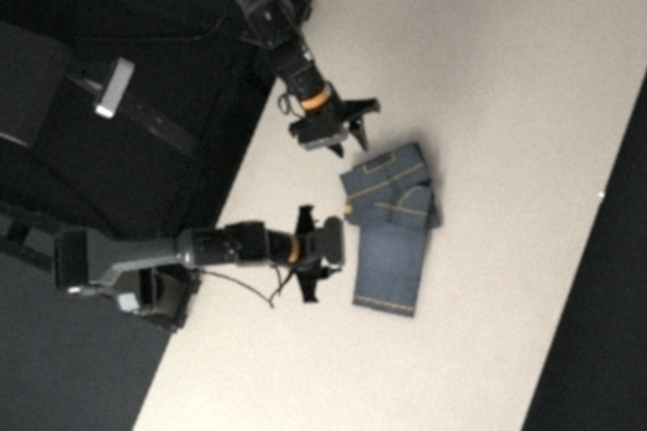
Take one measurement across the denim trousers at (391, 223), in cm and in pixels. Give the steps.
Actual span ≈ 30.7 cm
Edge pixels: (385, 152), (401, 315)
Span in pixels = √((401 - 385)² + (315 - 152)²) = 164 px
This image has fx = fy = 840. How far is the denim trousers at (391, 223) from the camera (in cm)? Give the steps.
Depth = focal length · actual span / span in pixels = 840 · 30.7 / 164 = 157.2 cm
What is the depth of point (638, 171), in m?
2.239
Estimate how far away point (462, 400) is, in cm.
149.6
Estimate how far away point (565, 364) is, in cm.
217.4
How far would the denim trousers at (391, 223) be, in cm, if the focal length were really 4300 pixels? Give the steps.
Depth = focal length · actual span / span in pixels = 4300 · 30.7 / 164 = 804.9 cm
